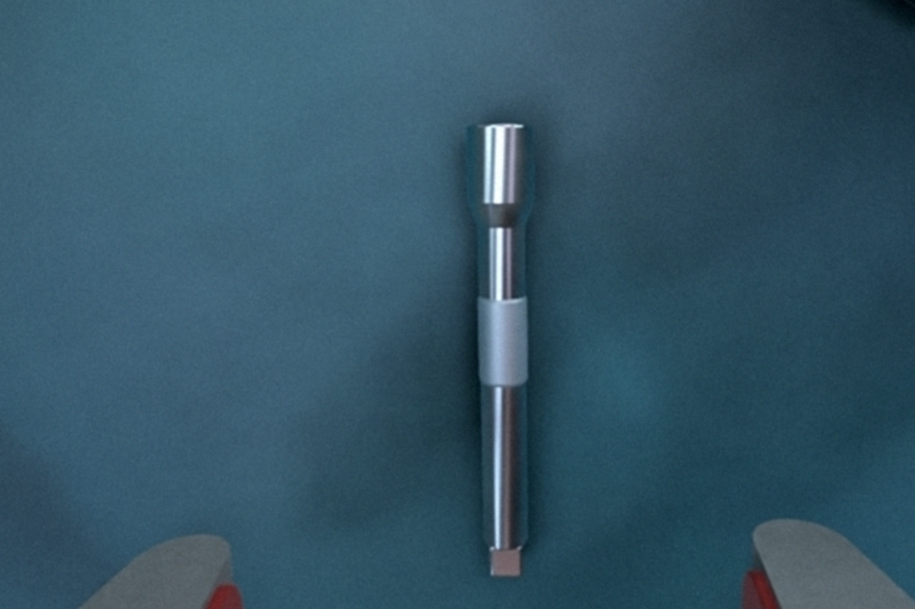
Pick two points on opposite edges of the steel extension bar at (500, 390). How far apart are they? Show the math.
Actual size: about 12.4 cm
Opposite edges: (500, 124), (500, 576)
Size in pixels = 576 - 124 = 452 px
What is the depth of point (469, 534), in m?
0.18
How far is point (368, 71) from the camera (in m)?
0.17
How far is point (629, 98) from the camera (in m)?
0.17
